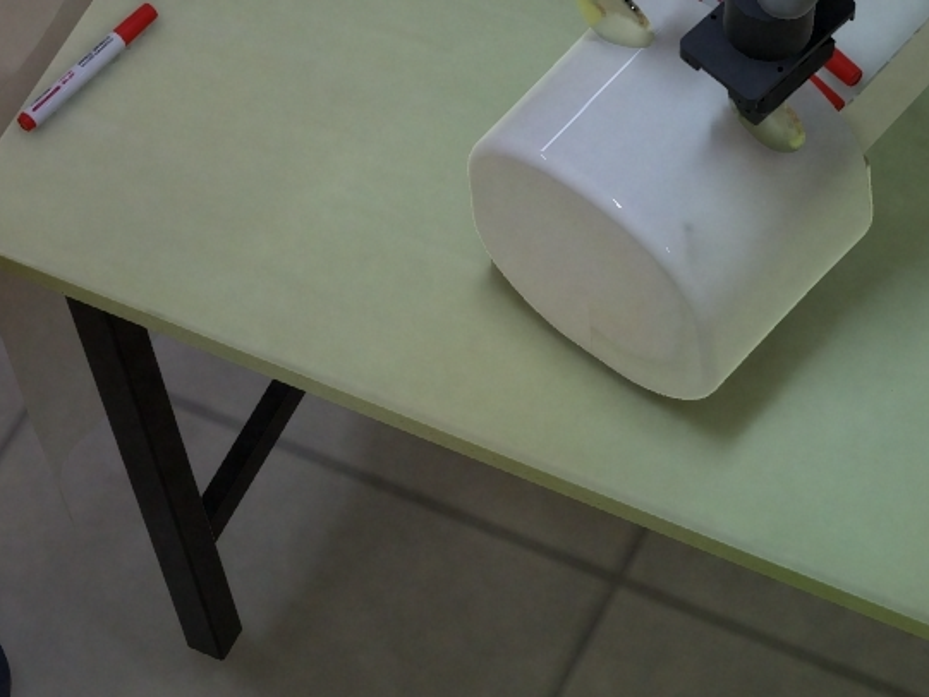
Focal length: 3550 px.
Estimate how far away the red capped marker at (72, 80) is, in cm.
275.5
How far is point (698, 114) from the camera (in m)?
2.363
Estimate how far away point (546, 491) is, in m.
3.346
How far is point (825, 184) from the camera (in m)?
2.397
